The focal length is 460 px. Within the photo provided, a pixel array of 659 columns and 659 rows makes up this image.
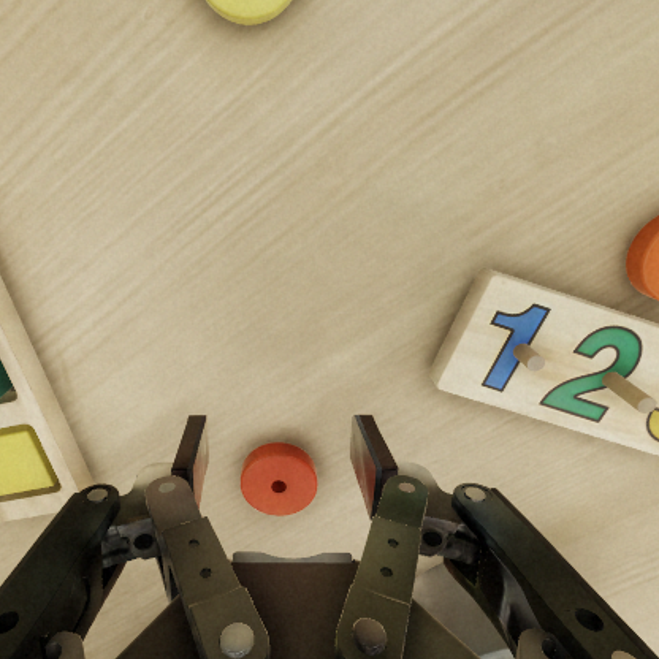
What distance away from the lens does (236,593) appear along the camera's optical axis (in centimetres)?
9.7

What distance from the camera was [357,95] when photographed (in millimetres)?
171

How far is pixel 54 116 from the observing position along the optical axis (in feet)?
0.53

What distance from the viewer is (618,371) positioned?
8.33 inches

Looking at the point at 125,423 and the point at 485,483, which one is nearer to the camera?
the point at 125,423

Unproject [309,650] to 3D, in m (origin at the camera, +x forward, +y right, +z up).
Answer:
(0.095, -0.005, -0.065)

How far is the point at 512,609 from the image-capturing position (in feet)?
0.40

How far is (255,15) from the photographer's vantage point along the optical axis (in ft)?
0.49

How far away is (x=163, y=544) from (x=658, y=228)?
0.20 metres

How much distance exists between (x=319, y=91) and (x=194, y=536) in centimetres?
15.2

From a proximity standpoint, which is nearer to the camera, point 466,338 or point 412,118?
point 412,118

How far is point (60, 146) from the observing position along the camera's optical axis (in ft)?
0.54

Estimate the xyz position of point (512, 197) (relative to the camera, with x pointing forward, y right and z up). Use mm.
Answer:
(192, 69, 52)

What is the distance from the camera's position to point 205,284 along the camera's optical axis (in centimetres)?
19.1

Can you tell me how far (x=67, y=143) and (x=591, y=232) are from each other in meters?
0.21

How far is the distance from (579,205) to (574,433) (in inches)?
4.19

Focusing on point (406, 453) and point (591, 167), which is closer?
point (591, 167)
